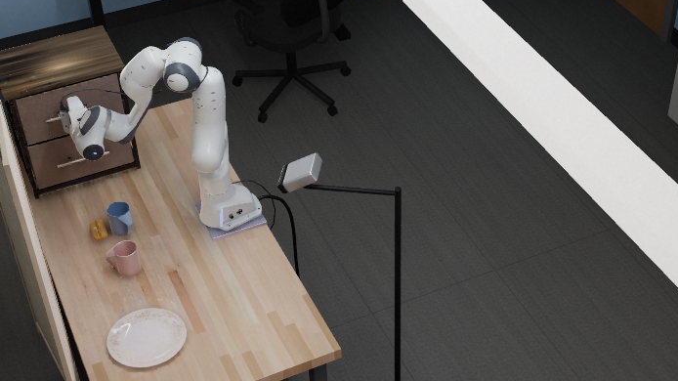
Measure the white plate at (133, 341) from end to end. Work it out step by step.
Physical size ≈ 25.3 cm
Edge pixels: (107, 337), (185, 337)
Apparent size = 185 − 107 = 78 px
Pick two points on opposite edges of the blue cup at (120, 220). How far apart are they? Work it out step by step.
Physical size ≈ 12.2 cm
Edge pixels: (116, 202), (124, 235)
Apparent size = √((124 − 116)² + (235 − 202)²) = 34 px
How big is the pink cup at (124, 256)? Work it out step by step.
Physical size ≈ 12.0 cm
Edge pixels: (114, 246), (139, 270)
Apparent size = √((139 − 114)² + (270 − 246)²) = 35 px
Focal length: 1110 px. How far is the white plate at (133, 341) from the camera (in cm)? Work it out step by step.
Depth = focal length × physical size / apparent size = 1110 × 25.3 / 78 = 360.0 cm
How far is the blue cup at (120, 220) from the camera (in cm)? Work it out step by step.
Depth = focal length × physical size / apparent size = 1110 × 12.2 / 34 = 398.3 cm
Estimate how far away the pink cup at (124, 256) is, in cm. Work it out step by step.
Depth = focal length × physical size / apparent size = 1110 × 12.0 / 35 = 380.6 cm
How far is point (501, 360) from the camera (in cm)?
453.9
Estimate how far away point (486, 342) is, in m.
4.616
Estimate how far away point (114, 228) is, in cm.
397.0
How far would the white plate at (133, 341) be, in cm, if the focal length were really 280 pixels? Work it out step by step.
Depth = focal length × physical size / apparent size = 280 × 25.3 / 78 = 90.8 cm
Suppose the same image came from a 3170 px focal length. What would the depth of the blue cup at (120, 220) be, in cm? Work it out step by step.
Depth = focal length × physical size / apparent size = 3170 × 12.2 / 34 = 1137.5 cm
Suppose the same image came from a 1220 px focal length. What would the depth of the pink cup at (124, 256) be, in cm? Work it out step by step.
Depth = focal length × physical size / apparent size = 1220 × 12.0 / 35 = 418.3 cm
